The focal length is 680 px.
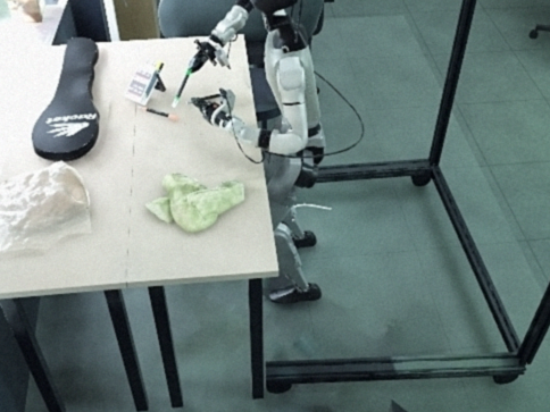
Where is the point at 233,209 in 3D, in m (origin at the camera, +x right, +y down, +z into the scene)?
(-0.120, 0.010, 1.953)

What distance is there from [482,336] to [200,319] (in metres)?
1.08

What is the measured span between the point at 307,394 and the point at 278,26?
4.179 ft

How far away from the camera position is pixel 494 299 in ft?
8.37

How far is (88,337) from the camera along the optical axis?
2.57 meters

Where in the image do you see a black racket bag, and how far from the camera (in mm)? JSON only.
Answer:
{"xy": [77, 115], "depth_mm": 2188}

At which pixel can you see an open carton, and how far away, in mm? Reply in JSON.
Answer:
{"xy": [21, 5], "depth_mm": 3177}

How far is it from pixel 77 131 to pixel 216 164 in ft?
1.48

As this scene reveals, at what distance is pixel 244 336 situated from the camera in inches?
101.25

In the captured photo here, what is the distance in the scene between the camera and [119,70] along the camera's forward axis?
2.45m

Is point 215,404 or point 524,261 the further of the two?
point 524,261

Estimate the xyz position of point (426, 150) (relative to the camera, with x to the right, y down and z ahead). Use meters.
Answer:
(0.758, -0.278, 3.353)

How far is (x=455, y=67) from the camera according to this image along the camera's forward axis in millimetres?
2701

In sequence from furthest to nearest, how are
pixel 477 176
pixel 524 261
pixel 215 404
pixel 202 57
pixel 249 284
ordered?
pixel 477 176
pixel 524 261
pixel 215 404
pixel 202 57
pixel 249 284

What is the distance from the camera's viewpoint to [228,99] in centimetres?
207.3

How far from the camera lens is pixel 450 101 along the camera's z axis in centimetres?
282.1

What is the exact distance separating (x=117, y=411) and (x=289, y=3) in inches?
58.22

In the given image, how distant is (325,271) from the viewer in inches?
110.11

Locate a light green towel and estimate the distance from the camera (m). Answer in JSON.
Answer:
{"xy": [193, 200], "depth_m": 1.914}

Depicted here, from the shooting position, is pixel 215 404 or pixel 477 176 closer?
pixel 215 404
